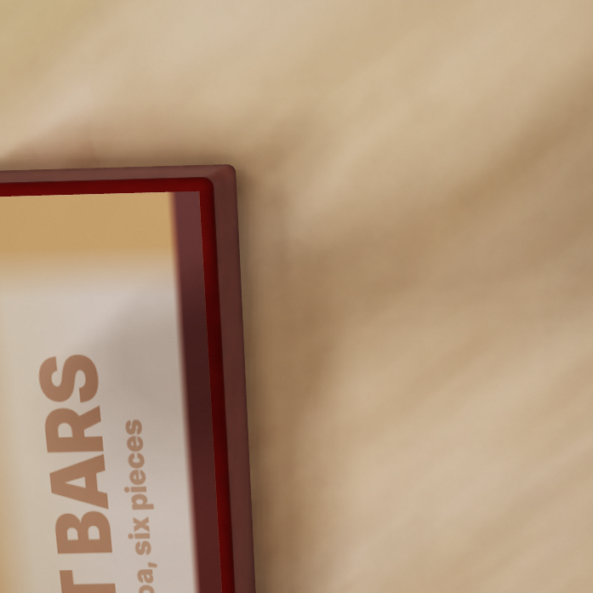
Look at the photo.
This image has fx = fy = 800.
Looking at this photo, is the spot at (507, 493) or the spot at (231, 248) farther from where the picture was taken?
spot at (507, 493)

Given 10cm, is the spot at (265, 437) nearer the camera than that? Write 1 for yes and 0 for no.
0

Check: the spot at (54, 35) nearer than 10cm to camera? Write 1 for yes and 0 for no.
0

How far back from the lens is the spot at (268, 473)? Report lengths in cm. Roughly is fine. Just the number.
20

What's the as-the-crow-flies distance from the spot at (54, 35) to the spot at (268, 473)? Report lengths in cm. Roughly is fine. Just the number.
11

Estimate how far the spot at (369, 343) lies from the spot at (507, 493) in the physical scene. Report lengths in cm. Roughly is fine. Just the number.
5

